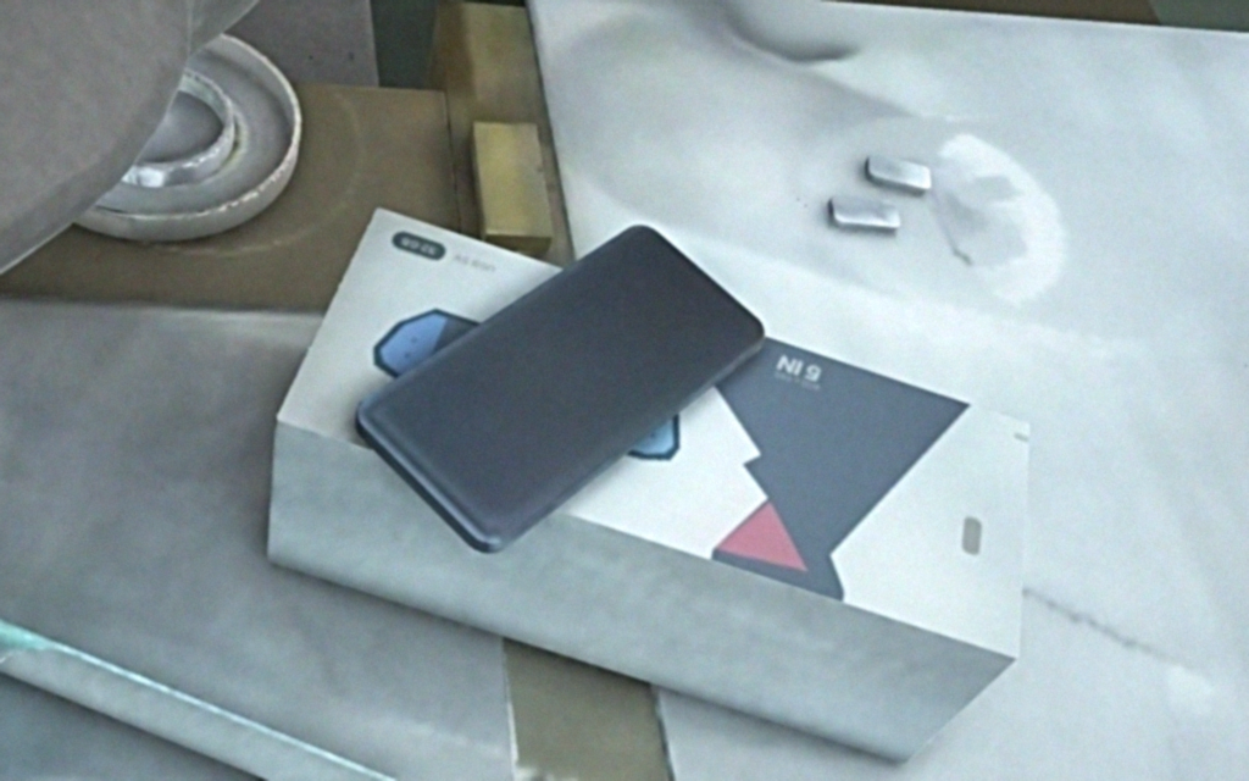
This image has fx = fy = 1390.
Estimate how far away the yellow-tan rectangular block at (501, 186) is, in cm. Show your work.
Physical span ≈ 3.5 cm
Endpoints: (475, 190), (545, 181)
Apparent span = sqrt((545 - 475)^2 + (190 - 181)^2) = 71 px
Depth = focal length * physical span / apparent span = 1390 * 3.5 / 71 = 68.5 cm
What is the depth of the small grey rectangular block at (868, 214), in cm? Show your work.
Physical span ≈ 3.9 cm
Endpoints: (828, 210), (898, 217)
Apparent span = sqrt((898 - 828)^2 + (217 - 210)^2) = 70 px
Depth = focal length * physical span / apparent span = 1390 * 3.9 / 70 = 77.4 cm
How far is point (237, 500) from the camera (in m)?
0.558
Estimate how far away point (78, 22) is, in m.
0.290
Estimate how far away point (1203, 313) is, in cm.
76.1
